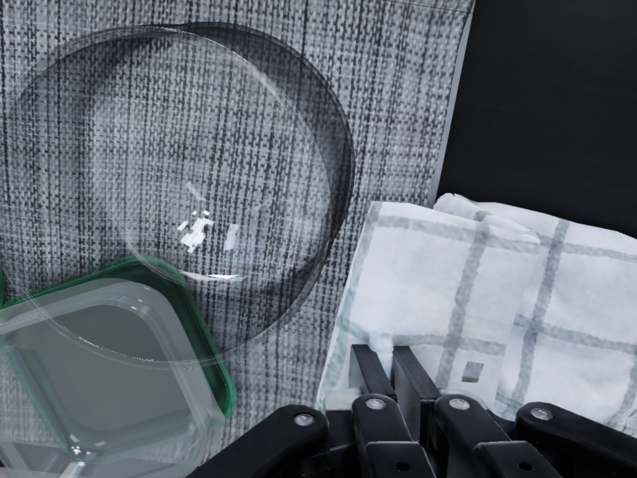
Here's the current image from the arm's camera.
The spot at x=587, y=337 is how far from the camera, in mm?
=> Roughly 199 mm
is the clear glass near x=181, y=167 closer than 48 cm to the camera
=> Yes
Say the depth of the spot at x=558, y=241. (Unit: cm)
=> Roughly 20.6 cm
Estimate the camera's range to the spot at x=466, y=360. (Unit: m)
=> Roughly 0.170 m
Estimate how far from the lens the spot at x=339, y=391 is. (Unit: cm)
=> Roughly 13.8 cm
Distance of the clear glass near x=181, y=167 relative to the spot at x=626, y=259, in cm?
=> Roughly 18.2 cm
